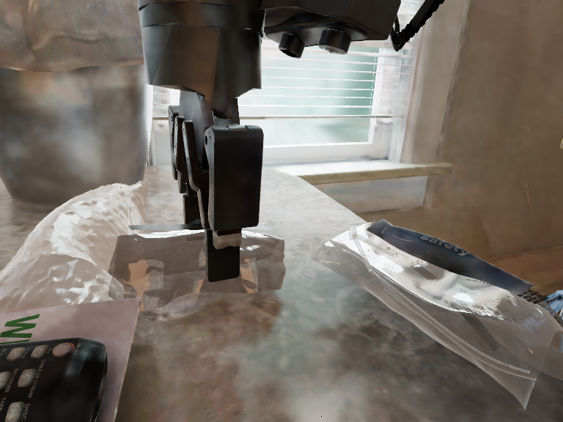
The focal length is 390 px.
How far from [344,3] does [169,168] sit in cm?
50.4

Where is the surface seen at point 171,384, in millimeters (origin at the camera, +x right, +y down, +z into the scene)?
(-62, 97, 218)

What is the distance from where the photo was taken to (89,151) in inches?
16.85

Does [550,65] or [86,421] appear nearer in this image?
[86,421]

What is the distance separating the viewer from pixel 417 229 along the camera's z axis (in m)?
1.12

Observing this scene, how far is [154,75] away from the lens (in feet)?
0.72

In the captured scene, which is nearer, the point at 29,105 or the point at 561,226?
the point at 29,105

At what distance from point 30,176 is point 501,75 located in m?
1.08

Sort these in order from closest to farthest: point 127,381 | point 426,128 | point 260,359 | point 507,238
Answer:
1. point 127,381
2. point 260,359
3. point 426,128
4. point 507,238

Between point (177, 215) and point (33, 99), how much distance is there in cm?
18.5

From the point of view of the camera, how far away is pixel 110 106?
0.42 meters

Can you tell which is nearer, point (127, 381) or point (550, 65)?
point (127, 381)

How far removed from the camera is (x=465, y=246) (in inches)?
49.11

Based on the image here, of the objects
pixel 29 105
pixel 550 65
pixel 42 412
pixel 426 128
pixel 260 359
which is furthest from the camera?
pixel 550 65

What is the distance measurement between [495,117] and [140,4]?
1082 millimetres

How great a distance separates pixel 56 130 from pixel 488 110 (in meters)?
1.03

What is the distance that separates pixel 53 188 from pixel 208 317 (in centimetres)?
27.6

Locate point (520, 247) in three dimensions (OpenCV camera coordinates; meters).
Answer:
(0.835, 0.129, 1.355)

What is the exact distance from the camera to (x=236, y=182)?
0.21 meters

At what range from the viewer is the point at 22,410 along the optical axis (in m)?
0.15

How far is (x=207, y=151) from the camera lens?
0.21 meters

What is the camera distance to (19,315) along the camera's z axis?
8.78 inches

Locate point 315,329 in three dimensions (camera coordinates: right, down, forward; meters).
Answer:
(0.024, 0.082, 0.270)
